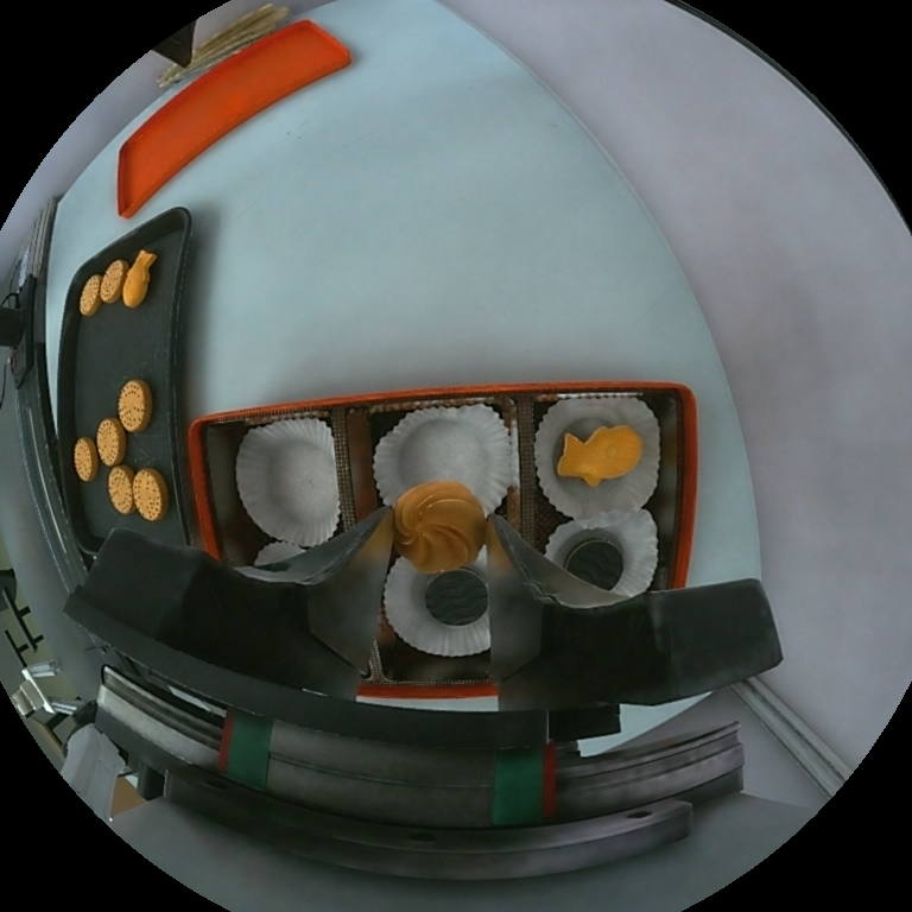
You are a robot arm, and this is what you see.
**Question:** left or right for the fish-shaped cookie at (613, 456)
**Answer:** Right.

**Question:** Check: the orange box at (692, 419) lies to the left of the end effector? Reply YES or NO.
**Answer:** NO.

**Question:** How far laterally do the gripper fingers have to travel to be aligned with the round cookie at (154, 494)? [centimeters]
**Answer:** Left 26.7 centimeters.

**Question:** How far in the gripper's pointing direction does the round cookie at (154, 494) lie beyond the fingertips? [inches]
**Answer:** 1.8 inches.

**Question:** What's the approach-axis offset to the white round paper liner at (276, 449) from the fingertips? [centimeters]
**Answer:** 8.2 centimeters.

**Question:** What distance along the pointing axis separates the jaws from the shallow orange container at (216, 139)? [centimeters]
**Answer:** 29.4 centimeters.

